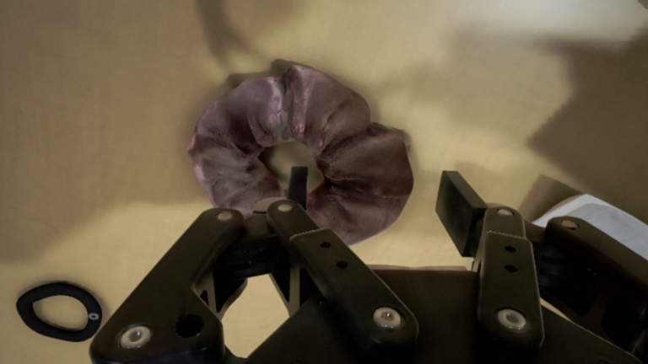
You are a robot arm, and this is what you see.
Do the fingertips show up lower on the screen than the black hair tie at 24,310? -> No.
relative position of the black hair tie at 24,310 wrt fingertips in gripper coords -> 208 mm left; 97 mm down; 27 mm forward.
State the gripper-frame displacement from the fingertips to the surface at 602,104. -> 113 mm right; 32 mm up; 18 mm forward.
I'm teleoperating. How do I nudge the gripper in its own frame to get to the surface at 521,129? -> 76 mm right; 20 mm up; 20 mm forward.
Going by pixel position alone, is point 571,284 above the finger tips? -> No.
